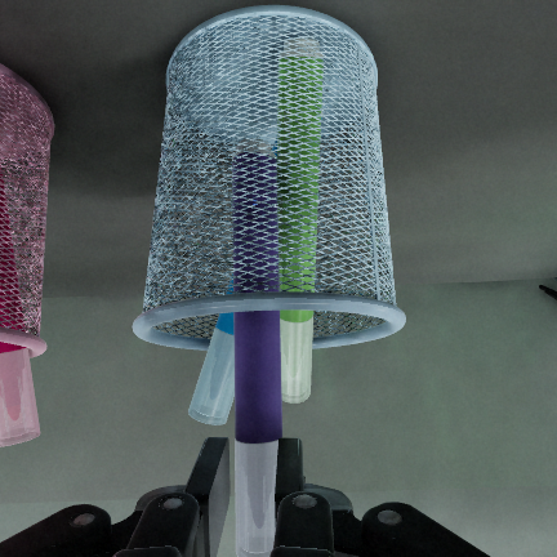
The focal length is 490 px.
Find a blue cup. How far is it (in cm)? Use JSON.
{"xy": [223, 101], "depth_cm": 19.9}
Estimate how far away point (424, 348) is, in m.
0.511
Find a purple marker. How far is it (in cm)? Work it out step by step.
Pixel: (253, 333)
Endpoints: (234, 377), (280, 376)
Apparent size = sqrt((280 - 234)**2 + (377 - 376)**2) = 46 px
True size ~ 1.5 cm
Depth = focal length * true size / apparent size = 490 * 1.5 / 46 = 16.0 cm
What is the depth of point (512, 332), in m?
0.514
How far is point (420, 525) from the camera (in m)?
0.102
